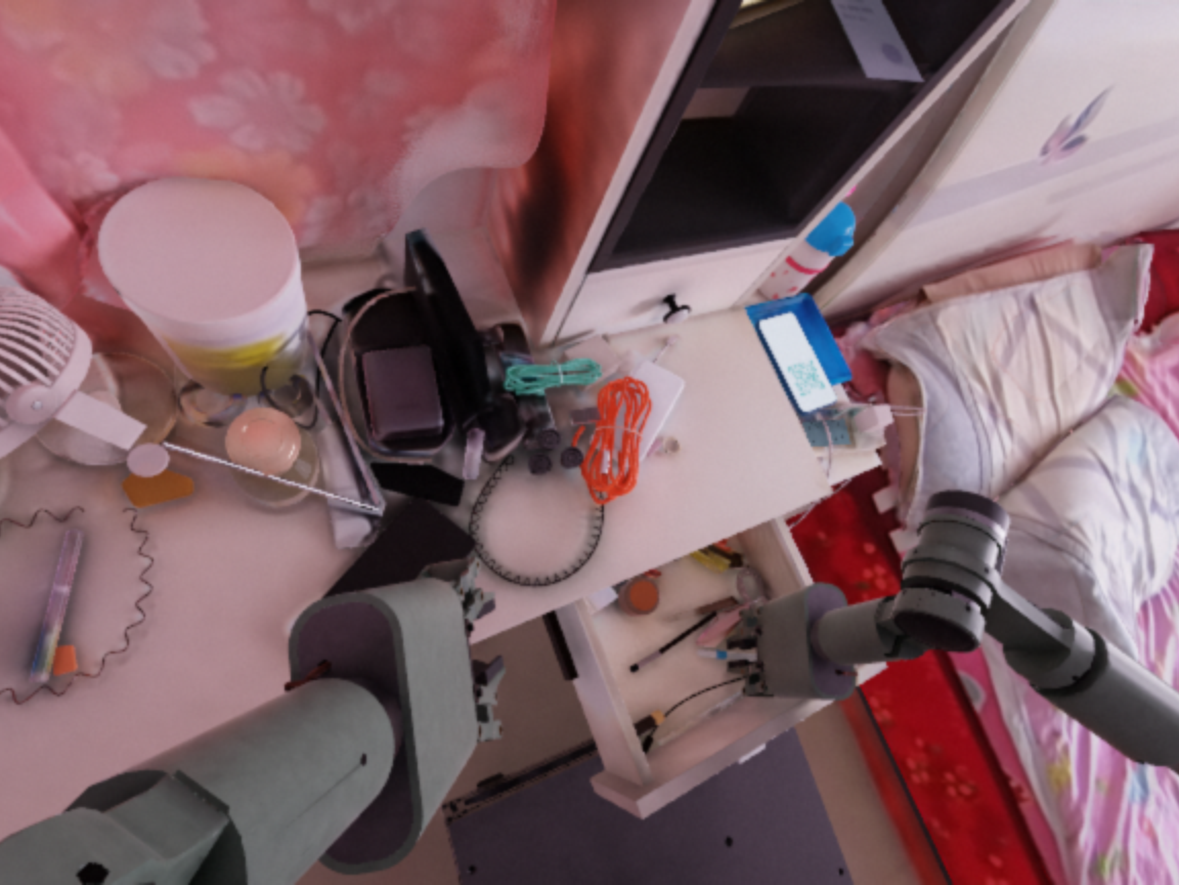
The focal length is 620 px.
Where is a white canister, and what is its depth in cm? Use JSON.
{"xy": [187, 253], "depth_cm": 41.6}
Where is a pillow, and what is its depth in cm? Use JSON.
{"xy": [956, 453], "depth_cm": 99.4}
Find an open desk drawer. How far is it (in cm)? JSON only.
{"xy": [613, 631], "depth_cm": 70.3}
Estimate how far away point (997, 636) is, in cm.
45.9
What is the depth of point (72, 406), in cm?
33.3
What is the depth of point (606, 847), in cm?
83.3
